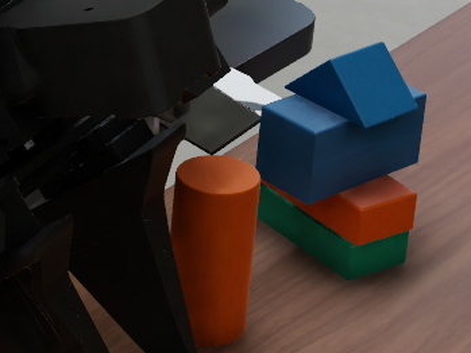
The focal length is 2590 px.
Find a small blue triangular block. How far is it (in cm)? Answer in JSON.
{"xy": [375, 96], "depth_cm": 93.7}
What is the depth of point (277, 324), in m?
0.916
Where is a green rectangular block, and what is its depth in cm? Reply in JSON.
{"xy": [289, 218], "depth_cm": 96.8}
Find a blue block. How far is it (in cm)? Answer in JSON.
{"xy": [313, 147], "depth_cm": 92.3}
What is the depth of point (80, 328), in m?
0.793
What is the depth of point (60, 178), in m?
0.850
